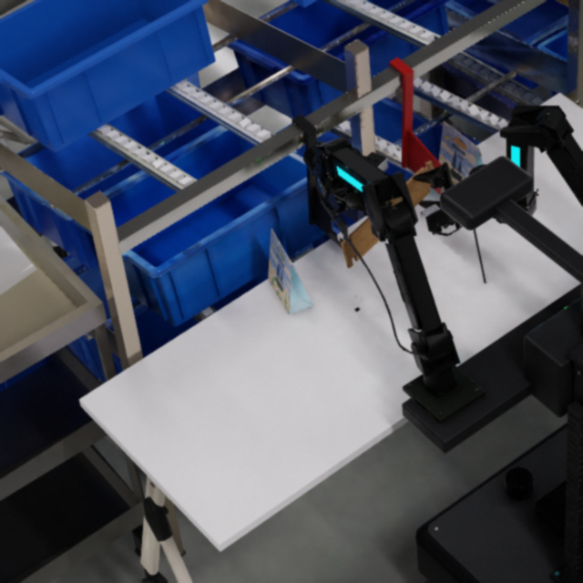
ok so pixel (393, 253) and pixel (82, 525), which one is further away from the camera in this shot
Pixel (82, 525)

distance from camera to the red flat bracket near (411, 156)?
4.59 m

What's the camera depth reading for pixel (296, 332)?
4.40 m

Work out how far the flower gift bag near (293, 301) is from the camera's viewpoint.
4.41 m

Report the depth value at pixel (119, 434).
4.25 m

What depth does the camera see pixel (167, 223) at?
4.19 m

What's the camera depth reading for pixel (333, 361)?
4.33 m

